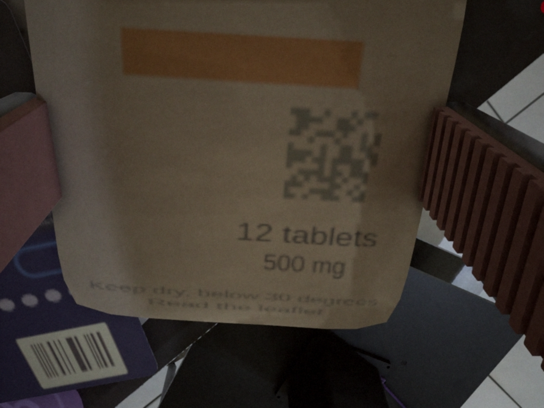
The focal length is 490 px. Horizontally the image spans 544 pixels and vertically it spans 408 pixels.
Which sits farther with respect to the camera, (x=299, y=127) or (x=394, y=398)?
(x=394, y=398)

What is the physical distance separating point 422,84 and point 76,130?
64 millimetres

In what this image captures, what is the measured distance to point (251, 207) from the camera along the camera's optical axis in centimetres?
9.9

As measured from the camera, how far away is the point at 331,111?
0.299ft

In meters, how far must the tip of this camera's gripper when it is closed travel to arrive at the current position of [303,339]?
0.88

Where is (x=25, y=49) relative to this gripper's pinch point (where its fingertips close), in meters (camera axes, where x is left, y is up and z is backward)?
(0.052, 0.022, -0.009)

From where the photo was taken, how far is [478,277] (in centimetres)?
7.5

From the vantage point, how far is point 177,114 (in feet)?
0.29

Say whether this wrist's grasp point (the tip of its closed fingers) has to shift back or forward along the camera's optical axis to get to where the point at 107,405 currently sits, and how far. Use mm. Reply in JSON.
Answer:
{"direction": "forward", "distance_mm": 78}

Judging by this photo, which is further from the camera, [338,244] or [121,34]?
[338,244]

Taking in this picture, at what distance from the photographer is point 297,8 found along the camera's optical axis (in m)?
0.08

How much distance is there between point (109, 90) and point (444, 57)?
6.1 centimetres

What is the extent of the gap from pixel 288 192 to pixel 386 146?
0.02 metres

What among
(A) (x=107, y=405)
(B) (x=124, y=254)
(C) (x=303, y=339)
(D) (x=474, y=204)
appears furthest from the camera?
(C) (x=303, y=339)

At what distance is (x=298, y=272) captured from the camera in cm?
10.6

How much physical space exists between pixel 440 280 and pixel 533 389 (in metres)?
0.82

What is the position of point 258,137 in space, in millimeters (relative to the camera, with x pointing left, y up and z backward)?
(3, 13, -92)

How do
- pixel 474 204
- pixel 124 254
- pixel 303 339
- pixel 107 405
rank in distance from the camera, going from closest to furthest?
pixel 474 204
pixel 124 254
pixel 107 405
pixel 303 339

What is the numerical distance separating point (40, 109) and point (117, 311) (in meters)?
0.05

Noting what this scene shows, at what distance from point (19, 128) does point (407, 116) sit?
0.222ft

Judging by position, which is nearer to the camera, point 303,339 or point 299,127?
point 299,127

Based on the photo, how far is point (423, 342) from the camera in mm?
947

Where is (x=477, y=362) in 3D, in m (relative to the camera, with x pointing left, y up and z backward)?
(-0.406, -0.312, -0.970)

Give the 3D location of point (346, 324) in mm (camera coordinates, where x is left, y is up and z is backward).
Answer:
(-17, -28, -115)

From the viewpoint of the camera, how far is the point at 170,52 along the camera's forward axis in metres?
0.09

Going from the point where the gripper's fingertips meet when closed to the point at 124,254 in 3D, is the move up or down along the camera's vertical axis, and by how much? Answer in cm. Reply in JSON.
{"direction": "down", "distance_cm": 2.5}

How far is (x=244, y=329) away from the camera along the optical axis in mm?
924
